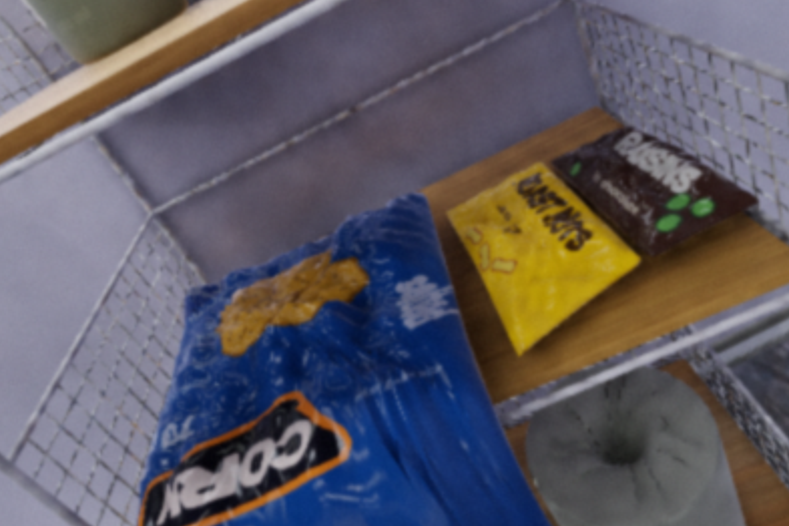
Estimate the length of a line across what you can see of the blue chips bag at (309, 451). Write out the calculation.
Actual size ≈ 14.0 cm
Edge pixels: (136, 521), (483, 383)
Apparent size = sqrt((483 - 136)^2 + (521 - 383)^2) = 373 px
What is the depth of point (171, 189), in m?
0.377
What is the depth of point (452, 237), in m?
0.318
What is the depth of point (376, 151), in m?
0.389
